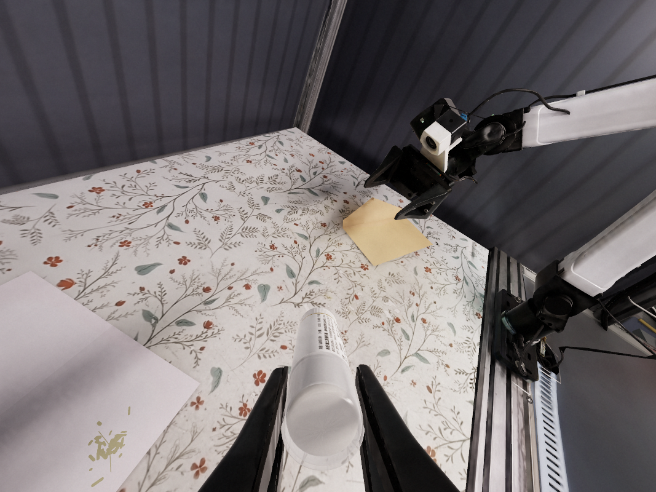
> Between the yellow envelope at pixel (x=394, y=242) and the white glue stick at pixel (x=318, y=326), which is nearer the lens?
The white glue stick.
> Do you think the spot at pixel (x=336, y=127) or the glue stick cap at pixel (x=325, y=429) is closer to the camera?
The glue stick cap at pixel (x=325, y=429).
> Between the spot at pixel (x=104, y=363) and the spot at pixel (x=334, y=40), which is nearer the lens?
The spot at pixel (x=104, y=363).
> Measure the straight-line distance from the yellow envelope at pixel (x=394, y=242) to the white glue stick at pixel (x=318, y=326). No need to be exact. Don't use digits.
Forty-nine centimetres.
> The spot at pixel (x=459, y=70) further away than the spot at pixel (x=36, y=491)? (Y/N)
Y.
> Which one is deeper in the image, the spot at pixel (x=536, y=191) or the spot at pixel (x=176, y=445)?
The spot at pixel (x=536, y=191).
